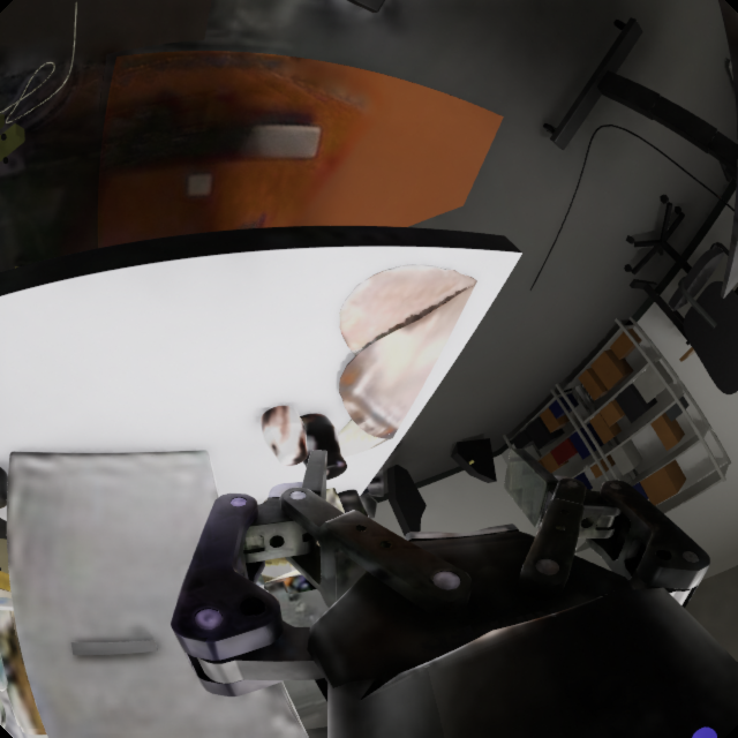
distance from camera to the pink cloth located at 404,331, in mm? 318 mm
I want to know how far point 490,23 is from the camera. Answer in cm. 55.3 cm
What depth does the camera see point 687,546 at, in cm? 6.5 cm
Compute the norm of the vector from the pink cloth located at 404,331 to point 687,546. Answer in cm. 27.5 cm
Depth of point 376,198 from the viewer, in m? 0.919 m
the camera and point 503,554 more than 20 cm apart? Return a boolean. False
